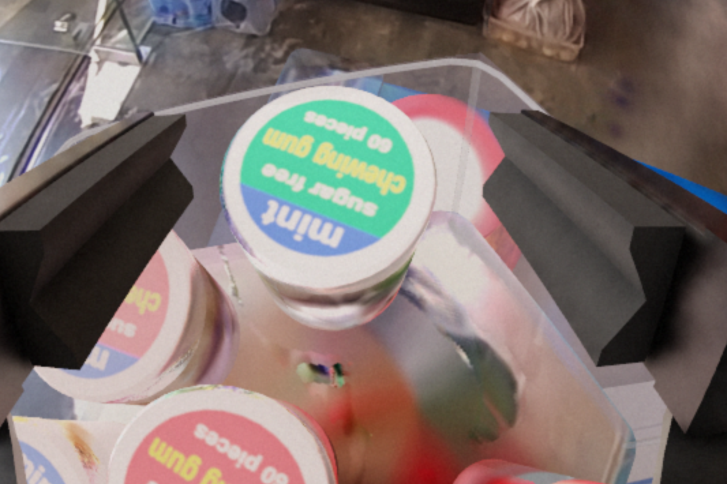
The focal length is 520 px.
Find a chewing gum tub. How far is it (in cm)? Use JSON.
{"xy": [304, 217], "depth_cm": 11.5}
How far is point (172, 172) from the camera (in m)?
0.107
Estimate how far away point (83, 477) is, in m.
0.101
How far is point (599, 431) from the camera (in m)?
0.169
